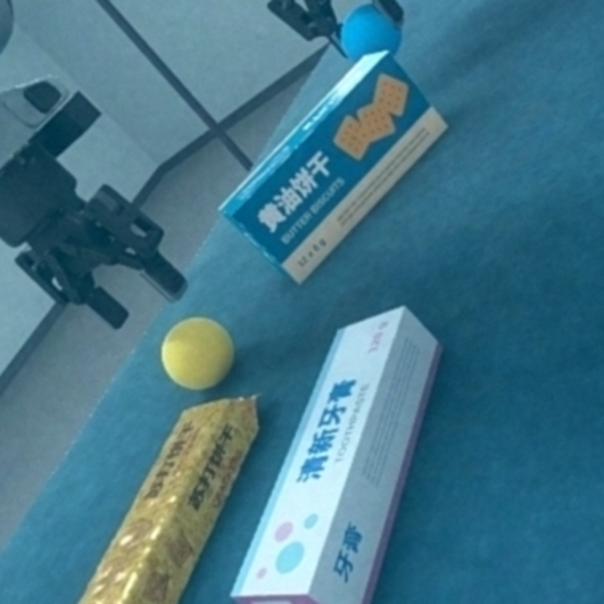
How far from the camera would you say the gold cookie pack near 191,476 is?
Roughly 50.4 centimetres from the viewpoint.
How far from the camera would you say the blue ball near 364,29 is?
Roughly 75.1 centimetres from the viewpoint.
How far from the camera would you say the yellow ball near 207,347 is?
Roughly 63.0 centimetres from the viewpoint.
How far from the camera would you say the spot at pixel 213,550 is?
Roughly 48.6 centimetres from the viewpoint.
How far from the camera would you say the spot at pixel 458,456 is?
Roughly 39.3 centimetres from the viewpoint.
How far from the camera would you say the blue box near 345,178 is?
Roughly 68.2 centimetres from the viewpoint.
